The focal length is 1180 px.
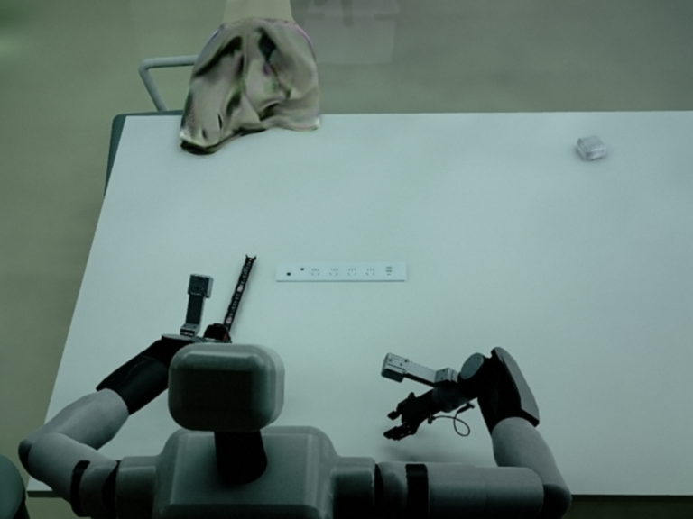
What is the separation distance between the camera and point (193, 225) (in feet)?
9.324

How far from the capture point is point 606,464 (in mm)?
2301

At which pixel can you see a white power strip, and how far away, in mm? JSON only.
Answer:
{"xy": [312, 268], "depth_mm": 2716}

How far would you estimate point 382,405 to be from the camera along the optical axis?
2.425m

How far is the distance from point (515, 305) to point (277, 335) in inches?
20.92

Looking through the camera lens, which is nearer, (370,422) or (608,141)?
(370,422)

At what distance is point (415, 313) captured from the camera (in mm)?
2609

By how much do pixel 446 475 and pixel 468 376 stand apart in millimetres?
421

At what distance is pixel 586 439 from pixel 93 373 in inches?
40.94

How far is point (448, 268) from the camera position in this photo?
2704mm

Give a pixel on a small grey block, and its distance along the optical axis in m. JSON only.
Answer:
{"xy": [595, 145], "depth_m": 2.949}

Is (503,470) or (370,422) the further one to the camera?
(370,422)

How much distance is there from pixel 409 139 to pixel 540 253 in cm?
52.3

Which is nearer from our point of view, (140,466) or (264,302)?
(140,466)

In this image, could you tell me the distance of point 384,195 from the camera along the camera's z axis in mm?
2897

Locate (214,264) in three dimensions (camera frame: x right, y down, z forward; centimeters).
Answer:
(-30.8, 1.2, 274.3)

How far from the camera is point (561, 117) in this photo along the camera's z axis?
3092 millimetres

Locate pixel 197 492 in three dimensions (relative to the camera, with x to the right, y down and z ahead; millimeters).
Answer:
(-212, 331, 1671)

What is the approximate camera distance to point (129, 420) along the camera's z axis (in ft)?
7.948
